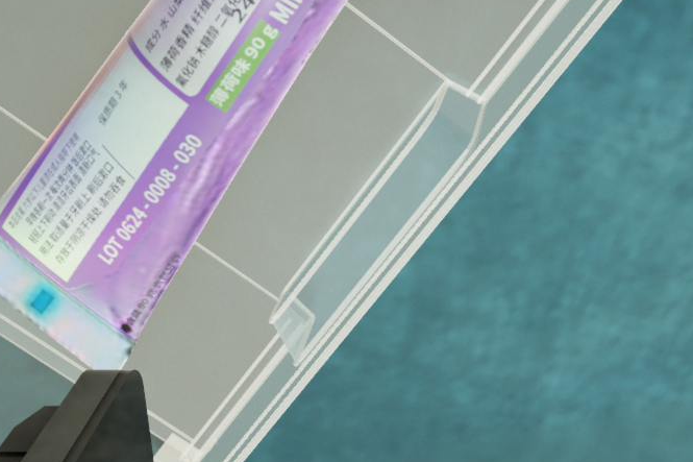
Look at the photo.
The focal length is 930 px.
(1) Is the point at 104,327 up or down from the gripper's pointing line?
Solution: Down.
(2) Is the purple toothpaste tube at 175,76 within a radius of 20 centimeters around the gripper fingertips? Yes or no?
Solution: Yes.
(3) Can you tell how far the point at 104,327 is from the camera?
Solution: 24.0 centimeters.
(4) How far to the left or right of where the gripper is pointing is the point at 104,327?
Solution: Left: 8.6 centimeters.
